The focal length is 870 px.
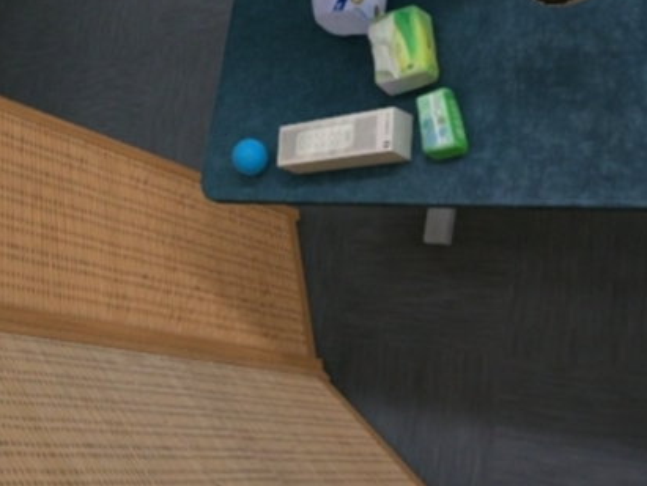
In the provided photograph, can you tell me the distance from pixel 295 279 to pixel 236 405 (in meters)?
0.620

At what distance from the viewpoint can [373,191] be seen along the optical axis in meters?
1.516

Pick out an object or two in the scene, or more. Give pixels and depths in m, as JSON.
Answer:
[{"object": "yellow green tissue pack", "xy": [402, 58], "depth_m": 1.467}, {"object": "long grey white box", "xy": [372, 131], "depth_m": 1.470}, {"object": "small green wipes pack", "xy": [438, 106], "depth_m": 1.433}]

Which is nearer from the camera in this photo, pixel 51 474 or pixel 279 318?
pixel 51 474

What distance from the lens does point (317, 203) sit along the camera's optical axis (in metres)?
1.595

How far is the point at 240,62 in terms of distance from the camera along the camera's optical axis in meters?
1.785

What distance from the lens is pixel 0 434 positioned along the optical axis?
4.389 feet

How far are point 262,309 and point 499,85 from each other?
1.092 metres

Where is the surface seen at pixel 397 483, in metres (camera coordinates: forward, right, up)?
(2.077, 0.175, -0.570)

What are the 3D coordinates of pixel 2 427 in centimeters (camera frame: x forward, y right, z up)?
(135.7, -50.3, -28.9)

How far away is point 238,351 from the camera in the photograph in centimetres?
216.3

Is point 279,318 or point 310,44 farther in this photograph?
point 279,318

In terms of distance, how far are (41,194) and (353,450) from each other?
3.073ft

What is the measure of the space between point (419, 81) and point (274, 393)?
0.941 meters

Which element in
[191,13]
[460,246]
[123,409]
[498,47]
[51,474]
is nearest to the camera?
[51,474]

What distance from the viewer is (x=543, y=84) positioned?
136.4 centimetres

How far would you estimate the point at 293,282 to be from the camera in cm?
246.9

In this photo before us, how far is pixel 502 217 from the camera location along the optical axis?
220.6cm
